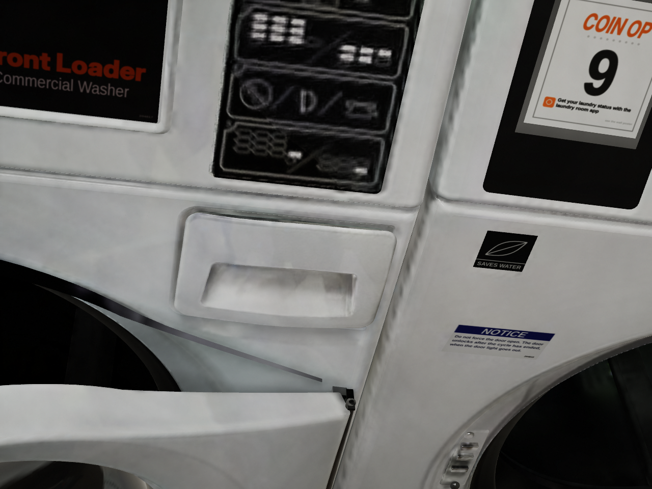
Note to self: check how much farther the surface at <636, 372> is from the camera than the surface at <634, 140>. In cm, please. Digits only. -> 67.5
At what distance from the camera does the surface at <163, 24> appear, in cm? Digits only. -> 58.8
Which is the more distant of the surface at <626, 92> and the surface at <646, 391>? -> surface at <646, 391>
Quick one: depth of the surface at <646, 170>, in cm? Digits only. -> 68.1
